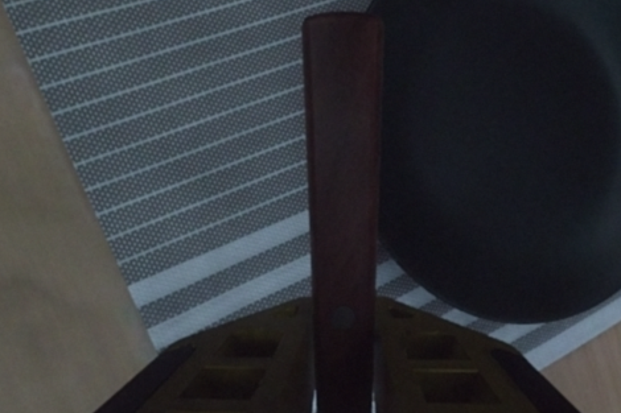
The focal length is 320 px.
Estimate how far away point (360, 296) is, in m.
0.07
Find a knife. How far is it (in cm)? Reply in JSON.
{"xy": [345, 268], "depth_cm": 6.7}
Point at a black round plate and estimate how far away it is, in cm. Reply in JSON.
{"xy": [490, 110], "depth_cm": 18.4}
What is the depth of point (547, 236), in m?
0.19
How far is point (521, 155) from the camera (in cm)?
18.7
